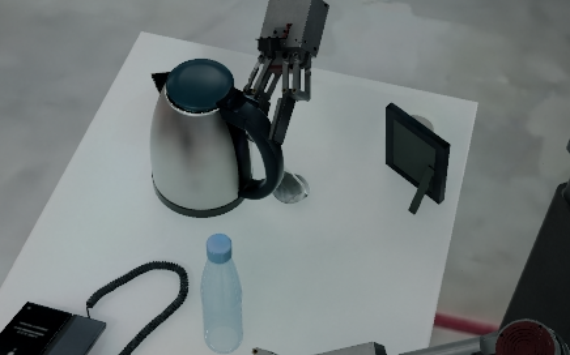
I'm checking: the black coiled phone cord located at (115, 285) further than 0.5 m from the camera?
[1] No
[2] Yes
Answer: 2
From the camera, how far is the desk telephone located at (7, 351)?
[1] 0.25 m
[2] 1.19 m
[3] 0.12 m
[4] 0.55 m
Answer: 2
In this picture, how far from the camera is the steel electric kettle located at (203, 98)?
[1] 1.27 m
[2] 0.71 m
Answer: 1
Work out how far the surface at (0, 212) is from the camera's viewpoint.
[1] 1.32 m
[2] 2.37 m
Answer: 2
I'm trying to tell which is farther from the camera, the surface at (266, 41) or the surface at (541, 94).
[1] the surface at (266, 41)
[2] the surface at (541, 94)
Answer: 2
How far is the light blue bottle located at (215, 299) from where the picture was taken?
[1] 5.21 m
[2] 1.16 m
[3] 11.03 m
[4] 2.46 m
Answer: 2
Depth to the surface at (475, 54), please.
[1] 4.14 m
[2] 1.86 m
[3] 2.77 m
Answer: 3
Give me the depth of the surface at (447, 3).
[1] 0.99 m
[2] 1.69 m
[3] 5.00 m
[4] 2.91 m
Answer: 4
